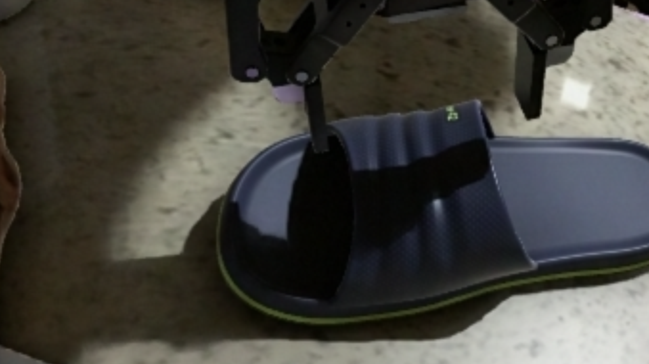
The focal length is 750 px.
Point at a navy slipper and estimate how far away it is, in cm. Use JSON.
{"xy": [420, 192], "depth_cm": 32.8}
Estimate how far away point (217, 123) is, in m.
0.42
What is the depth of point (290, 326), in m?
0.34
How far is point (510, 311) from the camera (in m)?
0.36
